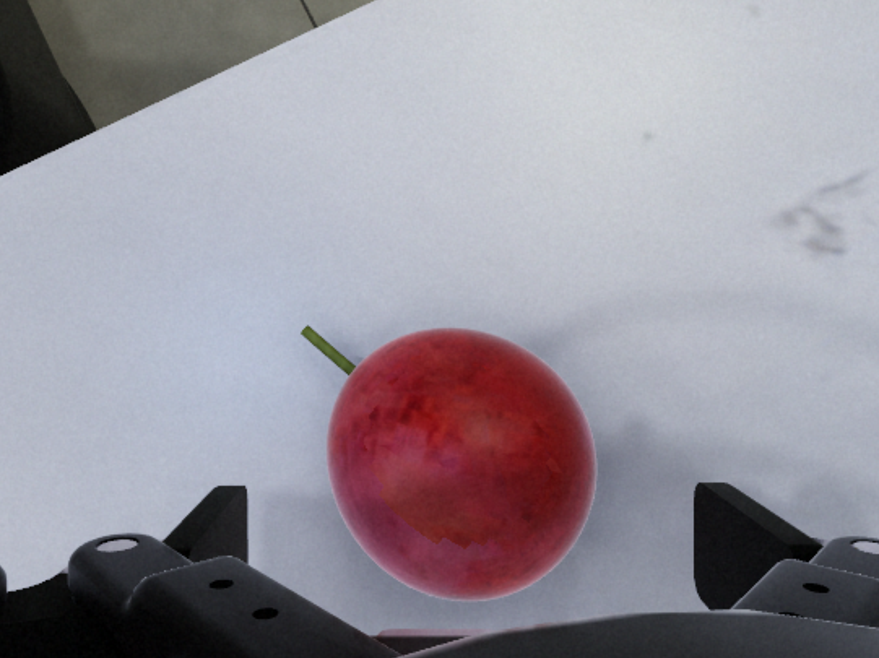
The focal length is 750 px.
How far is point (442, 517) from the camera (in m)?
0.150
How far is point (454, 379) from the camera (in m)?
0.159
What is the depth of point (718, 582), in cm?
13.2
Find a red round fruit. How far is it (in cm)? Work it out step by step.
Location: (468, 454)
Edges: (444, 599), (450, 328)
Apparent size = sqrt((450 - 444)^2 + (599 - 328)^2) = 271 px
Actual size: about 5.8 cm
Depth = focal length * actual size / apparent size = 750 * 5.8 / 271 = 16.1 cm
